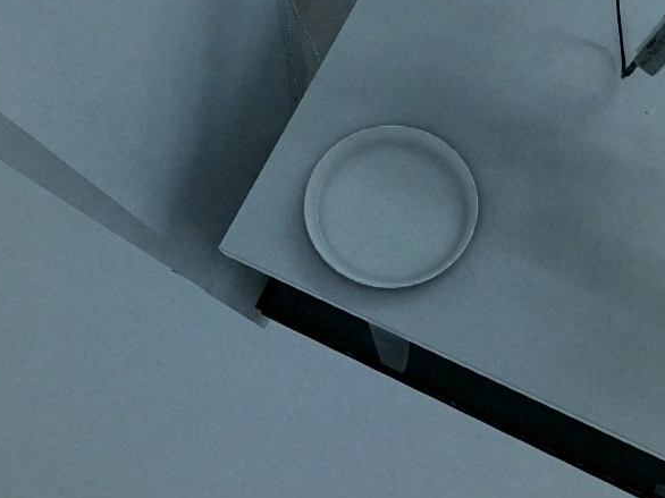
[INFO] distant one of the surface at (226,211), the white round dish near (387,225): the surface at (226,211)
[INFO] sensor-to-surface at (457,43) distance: 67.7 cm
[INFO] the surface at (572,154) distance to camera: 62.0 cm
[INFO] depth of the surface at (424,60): 67.5 cm
